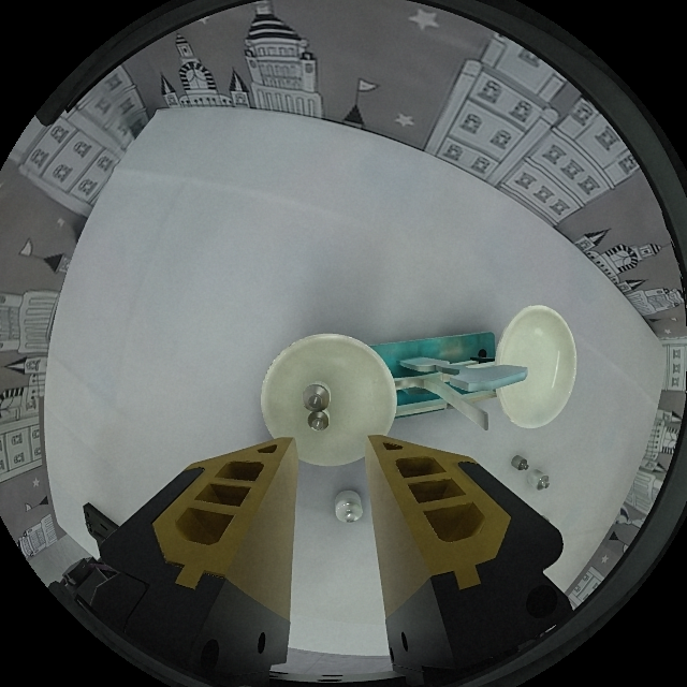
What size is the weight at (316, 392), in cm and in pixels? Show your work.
Actual size ≈ 1.5 cm
Edges: (316, 381), (316, 411)
Size in pixels = 411 − 381 = 30 px
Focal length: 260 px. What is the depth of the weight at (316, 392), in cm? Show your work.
Distance from the camera = focal length × actual size ÷ size in pixels = 260 × 1.5 ÷ 30 = 13.0 cm
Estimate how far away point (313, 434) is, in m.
0.14
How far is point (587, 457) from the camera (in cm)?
22.9
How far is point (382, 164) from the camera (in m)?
0.22
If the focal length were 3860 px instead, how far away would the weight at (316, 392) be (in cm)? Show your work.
Distance from the camera = focal length × actual size ÷ size in pixels = 3860 × 1.5 ÷ 30 = 193.0 cm
